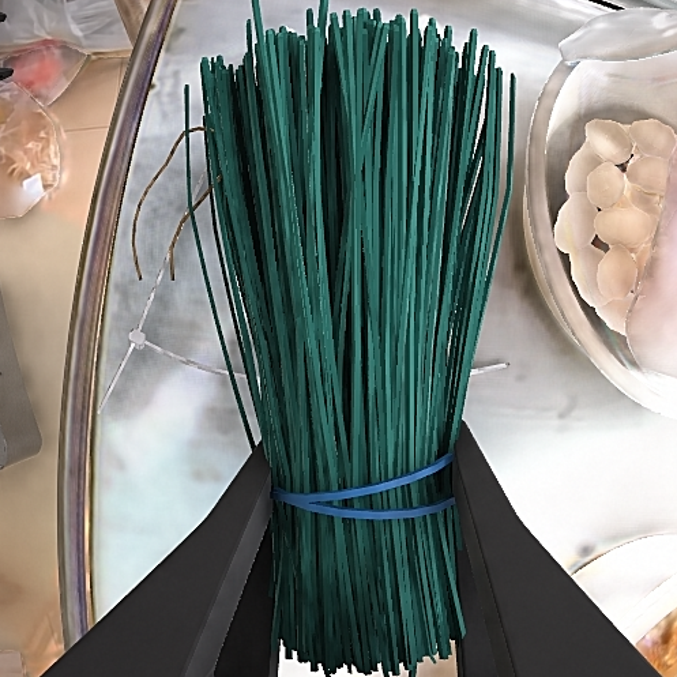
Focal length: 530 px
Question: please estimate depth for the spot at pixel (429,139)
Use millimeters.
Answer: About 85 mm.

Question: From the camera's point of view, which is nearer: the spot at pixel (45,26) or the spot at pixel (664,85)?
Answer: The spot at pixel (664,85).

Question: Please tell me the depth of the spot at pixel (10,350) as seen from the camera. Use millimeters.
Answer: About 1171 mm.

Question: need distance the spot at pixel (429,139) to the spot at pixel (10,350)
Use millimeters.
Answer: About 1381 mm.

